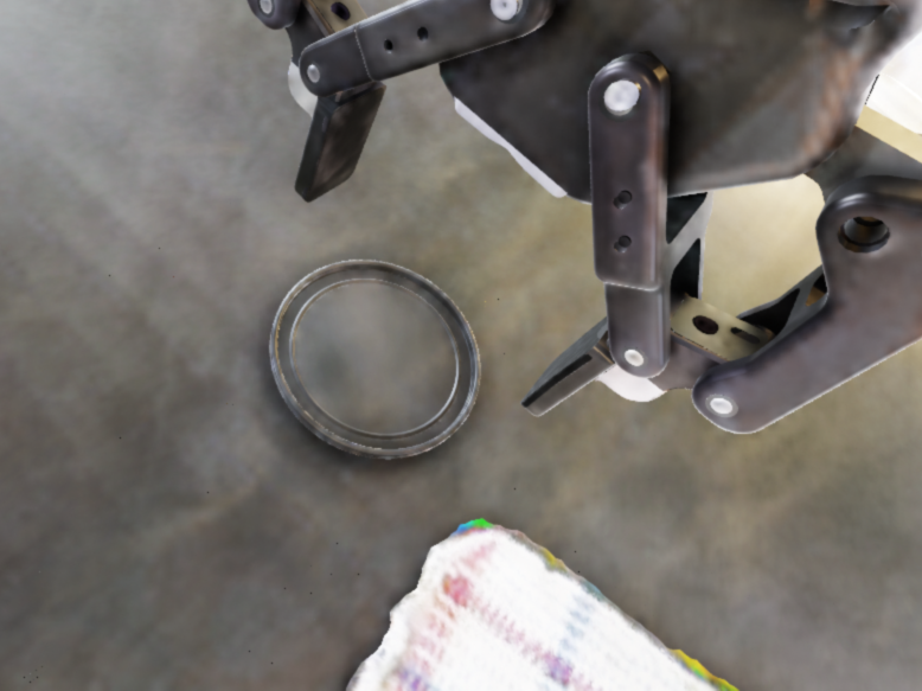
check: width of the black round lid < 4.6 centimetres? (Y/N)
N

